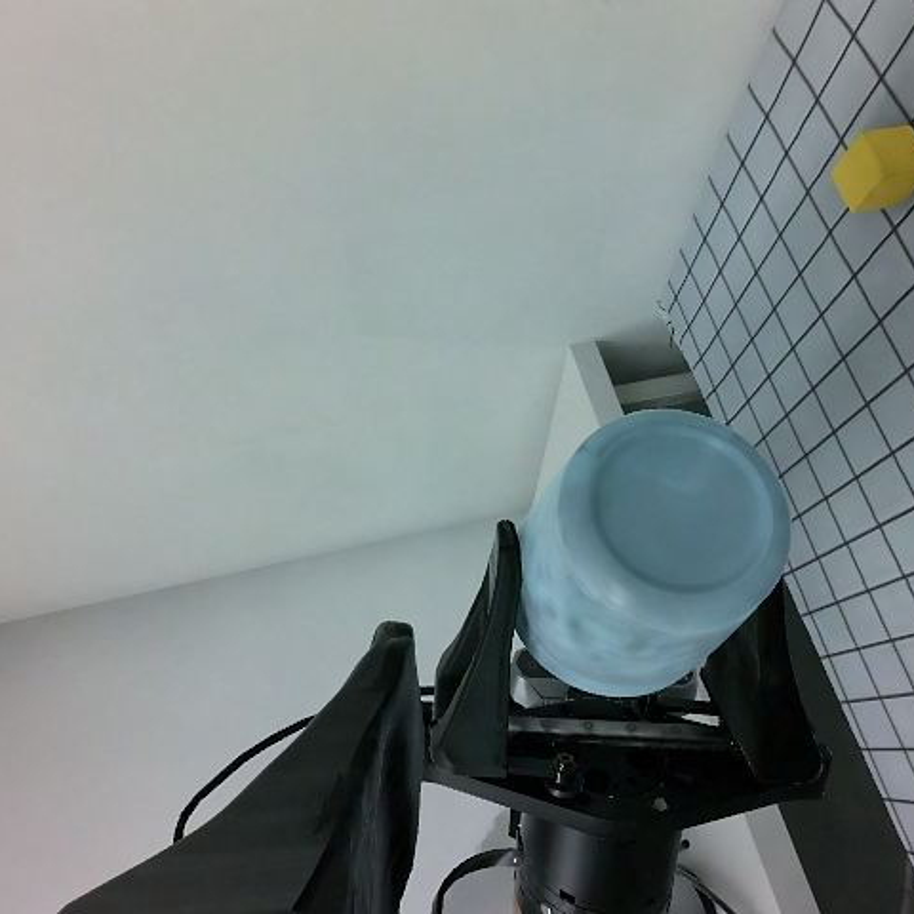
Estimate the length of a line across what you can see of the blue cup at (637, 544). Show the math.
True span ≈ 5.8 cm
Edges: (561, 468), (729, 636)
Span in the image = √((729 − 561)² + (636 − 468)²) = 238 px
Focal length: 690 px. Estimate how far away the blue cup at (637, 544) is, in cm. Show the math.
Depth = focal length × true span ÷ span in the image = 690 × 5.8 ÷ 238 = 16.8 cm
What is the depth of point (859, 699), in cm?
58.3
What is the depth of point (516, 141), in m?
0.565
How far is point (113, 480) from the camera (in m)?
0.910
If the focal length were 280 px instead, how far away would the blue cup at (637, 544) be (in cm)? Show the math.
Depth = focal length × true span ÷ span in the image = 280 × 5.8 ÷ 238 = 6.8 cm
